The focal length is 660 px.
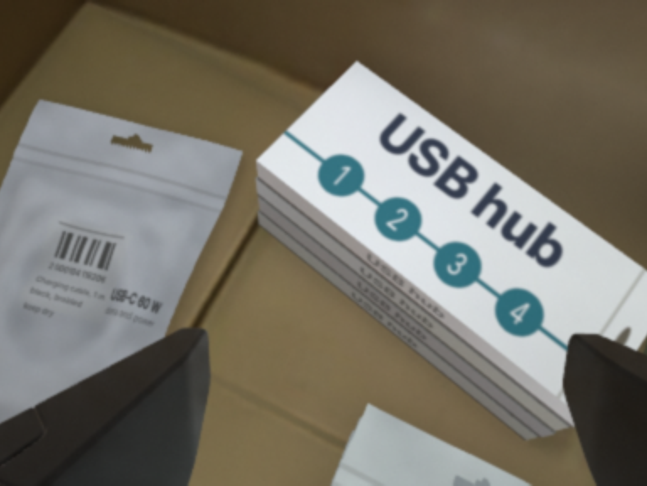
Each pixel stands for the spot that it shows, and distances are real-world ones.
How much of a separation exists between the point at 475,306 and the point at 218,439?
0.447ft

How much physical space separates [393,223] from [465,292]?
41 millimetres

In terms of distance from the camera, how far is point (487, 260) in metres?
0.267

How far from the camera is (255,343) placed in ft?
1.062

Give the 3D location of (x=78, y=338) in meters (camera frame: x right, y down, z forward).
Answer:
(-0.115, 0.044, 0.310)

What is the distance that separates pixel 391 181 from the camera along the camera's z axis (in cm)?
27.8

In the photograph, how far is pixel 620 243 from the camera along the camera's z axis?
13.33 inches

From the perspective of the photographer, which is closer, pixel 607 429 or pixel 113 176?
pixel 607 429

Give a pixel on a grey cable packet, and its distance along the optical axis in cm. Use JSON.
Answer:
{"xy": [66, 287], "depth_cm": 31.9}

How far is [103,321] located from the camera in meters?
0.315

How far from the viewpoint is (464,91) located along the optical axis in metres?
0.292

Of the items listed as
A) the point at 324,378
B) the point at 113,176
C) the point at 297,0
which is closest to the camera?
the point at 297,0

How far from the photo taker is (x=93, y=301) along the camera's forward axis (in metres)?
0.318

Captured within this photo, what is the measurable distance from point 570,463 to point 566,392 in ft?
0.763

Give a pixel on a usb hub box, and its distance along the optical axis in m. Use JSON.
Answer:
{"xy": [521, 397], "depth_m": 0.273}

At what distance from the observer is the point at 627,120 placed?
10.52 inches

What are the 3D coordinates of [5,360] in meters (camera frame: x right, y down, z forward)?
(-0.143, 0.053, 0.300)

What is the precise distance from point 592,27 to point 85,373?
255mm

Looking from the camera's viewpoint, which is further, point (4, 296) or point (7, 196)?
point (7, 196)
